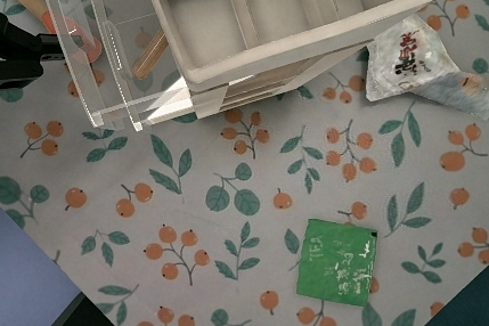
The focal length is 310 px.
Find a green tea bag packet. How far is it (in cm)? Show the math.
Location: (349, 258)
Opposite edges: (330, 300), (343, 224)
Size in the image = √((343 - 330)² + (300 - 224)²) = 77 px
True size ≈ 9.6 cm
Distance = focal length · true size / size in the image = 310 · 9.6 / 77 = 38.6 cm
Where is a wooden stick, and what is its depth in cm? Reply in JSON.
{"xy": [149, 55], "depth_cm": 25.1}
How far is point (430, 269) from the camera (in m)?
0.398
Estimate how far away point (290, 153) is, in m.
0.395
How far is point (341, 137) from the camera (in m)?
0.400
